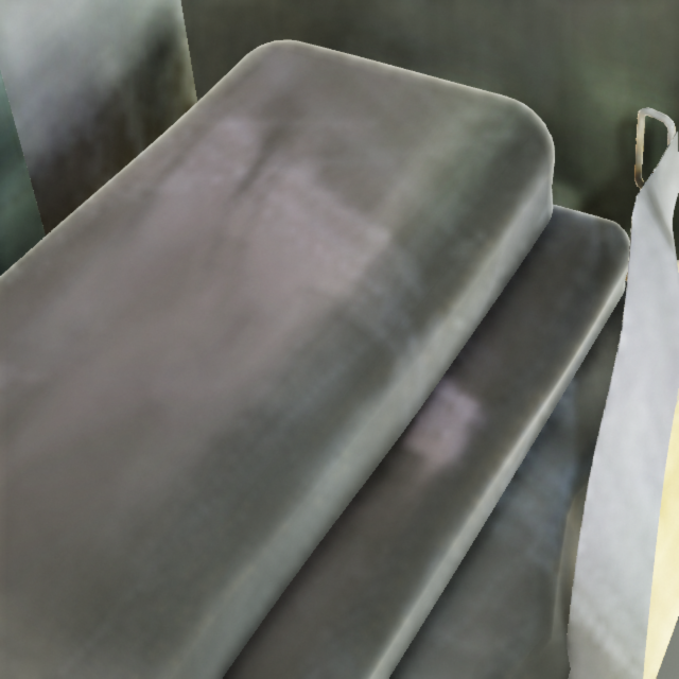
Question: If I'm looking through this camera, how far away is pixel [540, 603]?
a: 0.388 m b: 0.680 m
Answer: b

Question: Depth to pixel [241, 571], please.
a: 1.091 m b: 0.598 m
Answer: b

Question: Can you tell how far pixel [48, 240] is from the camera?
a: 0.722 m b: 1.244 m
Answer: a

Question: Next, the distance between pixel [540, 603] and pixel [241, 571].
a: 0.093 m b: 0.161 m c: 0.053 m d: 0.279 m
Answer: b

